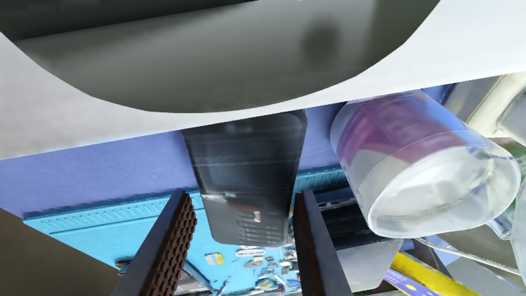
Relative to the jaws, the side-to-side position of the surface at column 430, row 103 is 9.7 cm to the right.
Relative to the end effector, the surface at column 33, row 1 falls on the left.
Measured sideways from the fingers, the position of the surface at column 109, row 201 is 12.7 cm to the left.
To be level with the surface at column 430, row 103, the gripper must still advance 3.6 cm.
